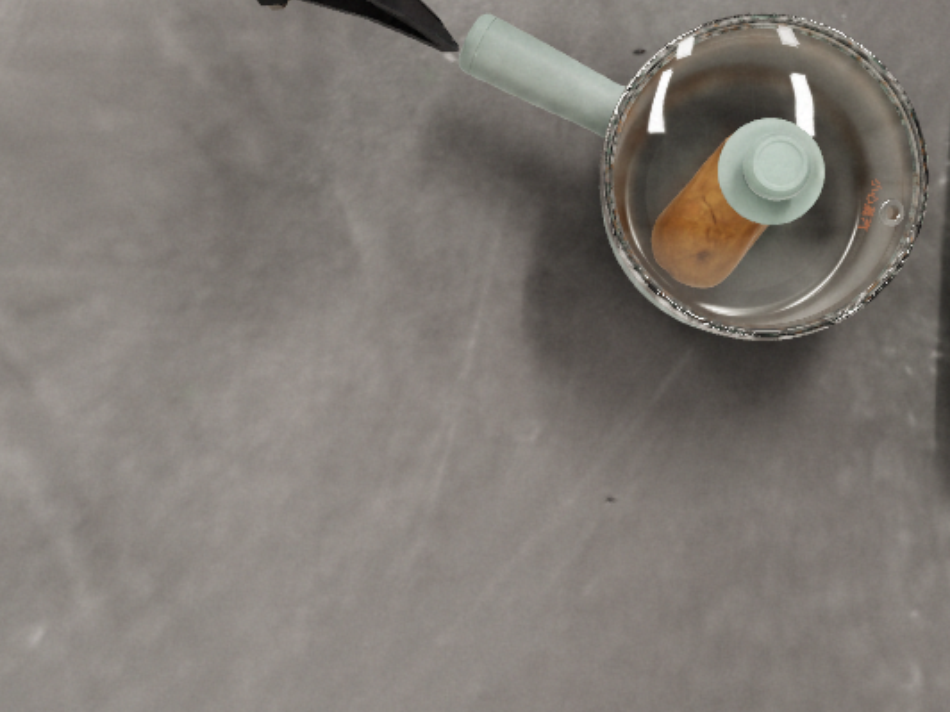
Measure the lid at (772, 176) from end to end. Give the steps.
Real span ≈ 15.5 cm
Edges: (603, 176), (928, 176)
Span in the image = 928 − 603 = 325 px
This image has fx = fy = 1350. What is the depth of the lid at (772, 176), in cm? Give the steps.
Distance = focal length × real span / span in the image = 1350 × 15.5 / 325 = 64.4 cm
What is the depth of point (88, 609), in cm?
71.9
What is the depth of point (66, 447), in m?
0.722
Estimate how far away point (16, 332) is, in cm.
72.3
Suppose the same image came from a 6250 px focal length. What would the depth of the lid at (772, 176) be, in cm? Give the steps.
Distance = focal length × real span / span in the image = 6250 × 15.5 / 325 = 298.1 cm
